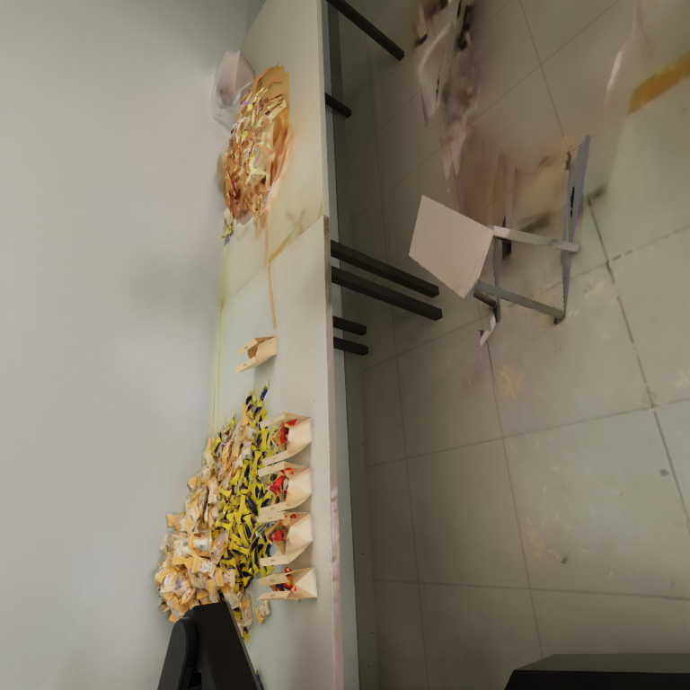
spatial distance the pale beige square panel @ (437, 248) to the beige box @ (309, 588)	0.96m
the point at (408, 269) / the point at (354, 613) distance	1.48m
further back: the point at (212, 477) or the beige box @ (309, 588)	The point at (212, 477)
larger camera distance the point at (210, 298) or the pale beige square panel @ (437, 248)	The point at (210, 298)
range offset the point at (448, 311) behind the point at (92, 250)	0.25m
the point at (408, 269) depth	2.11m
